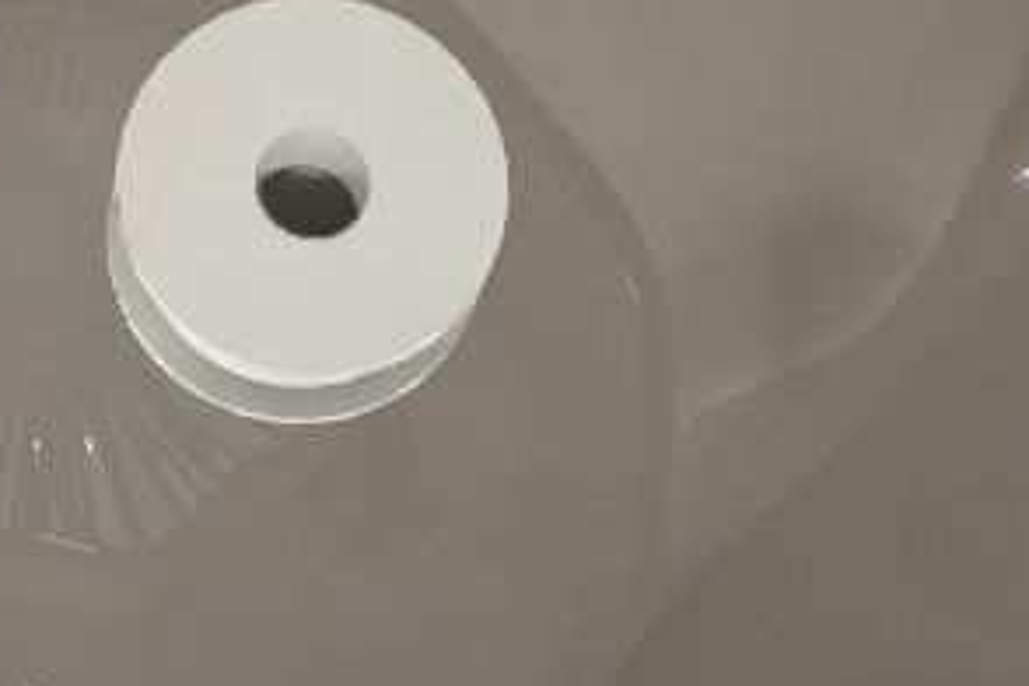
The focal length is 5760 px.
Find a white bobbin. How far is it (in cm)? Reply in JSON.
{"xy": [243, 239], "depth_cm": 29.7}
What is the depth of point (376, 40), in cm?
30.0
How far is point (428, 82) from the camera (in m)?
0.30
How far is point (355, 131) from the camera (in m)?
0.30
